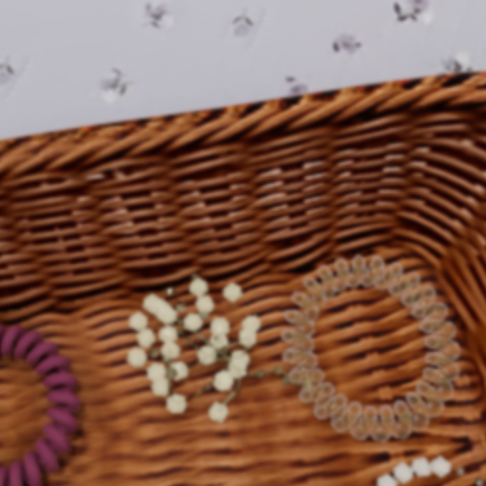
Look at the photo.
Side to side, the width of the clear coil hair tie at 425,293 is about 5.2 cm.
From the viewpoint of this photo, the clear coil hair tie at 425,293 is 21.7 cm away.
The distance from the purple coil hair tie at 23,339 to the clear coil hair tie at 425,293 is 12.5 cm.
